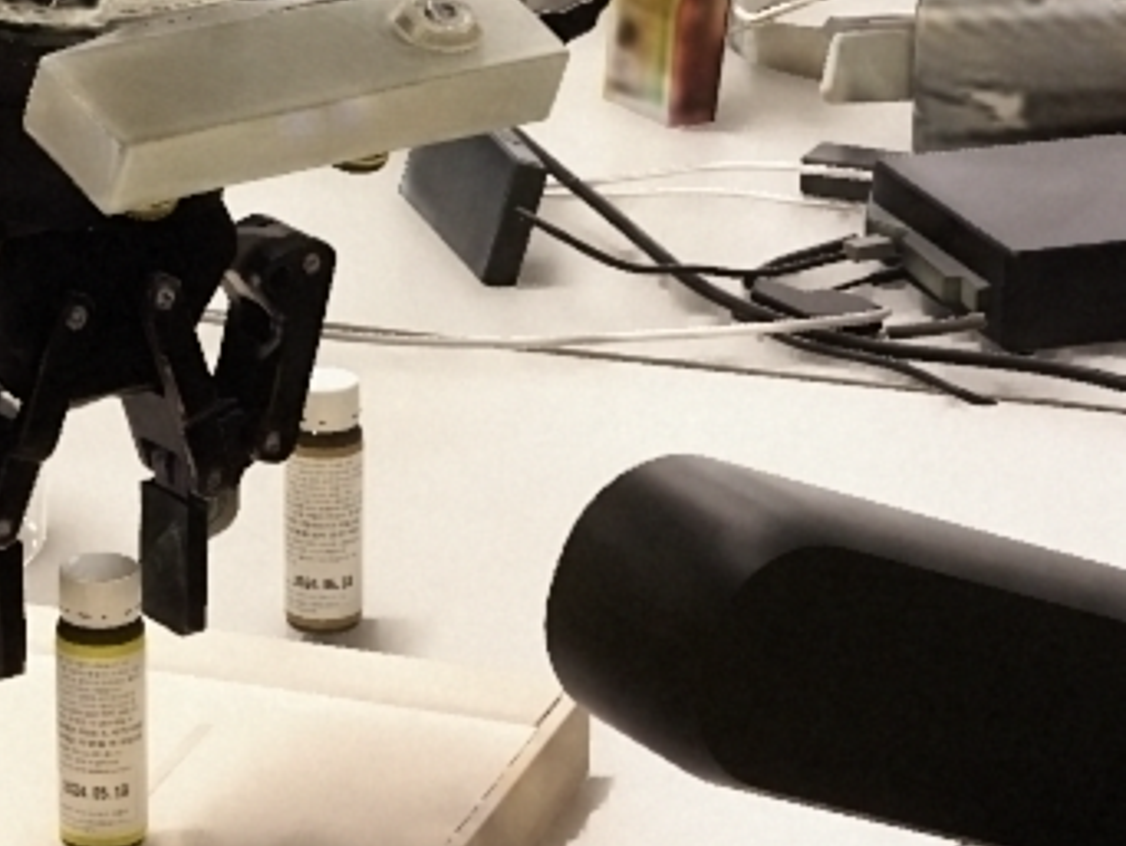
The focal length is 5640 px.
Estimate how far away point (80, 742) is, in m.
1.451
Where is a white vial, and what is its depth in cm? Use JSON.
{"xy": [330, 475], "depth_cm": 165.2}
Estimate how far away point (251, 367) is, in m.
1.470
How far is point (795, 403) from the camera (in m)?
1.854
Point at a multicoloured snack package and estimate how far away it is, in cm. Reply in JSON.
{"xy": [673, 34], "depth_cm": 213.0}
